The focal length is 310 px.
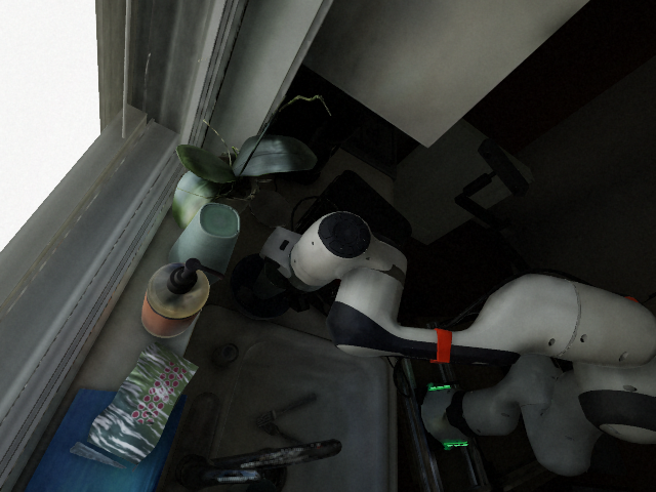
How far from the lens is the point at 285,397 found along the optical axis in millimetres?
908

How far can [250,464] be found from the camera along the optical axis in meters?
0.536

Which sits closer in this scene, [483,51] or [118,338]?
[118,338]

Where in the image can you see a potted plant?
[232,183]

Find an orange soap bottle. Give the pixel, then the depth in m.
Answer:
(179, 310), 0.336 m

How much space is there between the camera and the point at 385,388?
0.859m

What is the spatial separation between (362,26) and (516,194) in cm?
55.9

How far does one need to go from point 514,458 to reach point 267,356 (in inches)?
39.60

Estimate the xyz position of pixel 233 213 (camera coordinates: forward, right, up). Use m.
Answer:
(0.418, -0.129, 0.044)

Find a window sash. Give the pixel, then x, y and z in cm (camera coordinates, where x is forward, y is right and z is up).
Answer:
[83, 332], at (33.3, -26.5, -9.4)

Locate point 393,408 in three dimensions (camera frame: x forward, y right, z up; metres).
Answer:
(0.864, 0.183, -0.456)

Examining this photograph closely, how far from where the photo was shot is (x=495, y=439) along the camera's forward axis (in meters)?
1.116

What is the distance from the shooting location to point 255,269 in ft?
2.710

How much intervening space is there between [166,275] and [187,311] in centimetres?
4.6

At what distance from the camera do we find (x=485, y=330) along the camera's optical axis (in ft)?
1.314

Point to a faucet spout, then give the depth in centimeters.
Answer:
(271, 457), 54.1 centimeters

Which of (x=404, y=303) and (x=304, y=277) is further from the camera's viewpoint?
(x=404, y=303)

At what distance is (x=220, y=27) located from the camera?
0.348 metres

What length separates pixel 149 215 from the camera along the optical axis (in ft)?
1.401

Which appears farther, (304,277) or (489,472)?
(489,472)

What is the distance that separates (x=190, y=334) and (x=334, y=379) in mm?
631
